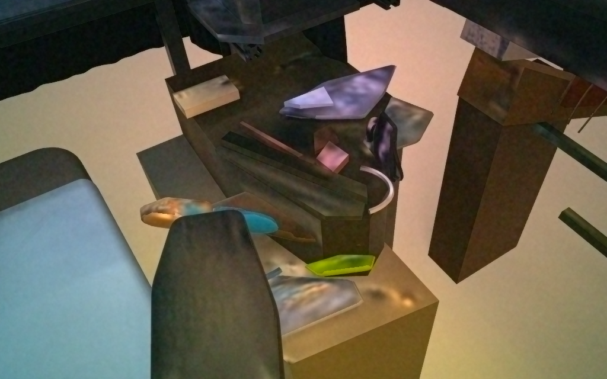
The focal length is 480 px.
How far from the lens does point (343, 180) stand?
59.1 centimetres

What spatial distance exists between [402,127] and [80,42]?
3.731 ft

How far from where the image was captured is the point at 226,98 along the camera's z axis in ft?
2.407

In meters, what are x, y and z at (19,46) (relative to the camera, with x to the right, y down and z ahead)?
(-0.784, -0.395, 1.322)

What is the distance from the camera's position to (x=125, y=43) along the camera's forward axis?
4.799ft

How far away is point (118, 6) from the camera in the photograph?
64.0 centimetres

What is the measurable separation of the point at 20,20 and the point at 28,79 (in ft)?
2.972

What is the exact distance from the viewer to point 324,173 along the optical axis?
0.602 m

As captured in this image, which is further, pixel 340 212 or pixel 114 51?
pixel 114 51

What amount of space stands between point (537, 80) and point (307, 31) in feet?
1.259

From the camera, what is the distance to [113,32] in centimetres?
142.3

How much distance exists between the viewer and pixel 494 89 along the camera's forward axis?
775 millimetres

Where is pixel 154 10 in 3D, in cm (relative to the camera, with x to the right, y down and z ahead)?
(-43.7, -52.4, 140.6)

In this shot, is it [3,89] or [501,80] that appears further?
[3,89]

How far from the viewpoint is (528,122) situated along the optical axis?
0.790 metres

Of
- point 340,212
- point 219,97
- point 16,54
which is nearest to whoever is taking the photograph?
point 340,212

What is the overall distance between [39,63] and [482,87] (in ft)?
3.991
